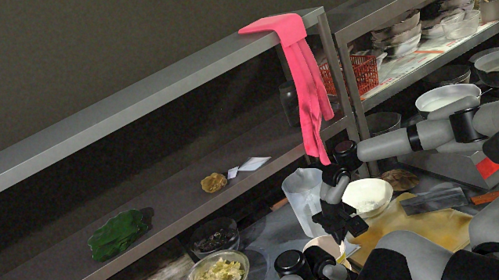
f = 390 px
Which of these is closer to the viewer: the pink towel near (x=309, y=91) or the metal shelf near (x=429, y=66)?
A) the metal shelf
B) the pink towel
Answer: B) the pink towel
Whats the length of the greens near (x=104, y=241)
A) 0.10 meters
B) 0.19 meters
C) 0.05 meters
D) 0.38 meters
Answer: B) 0.19 meters
From where this photo was taken, how far away is the greens near (x=104, y=241)?
A) 1.95 meters
B) 1.16 meters
Answer: B) 1.16 meters
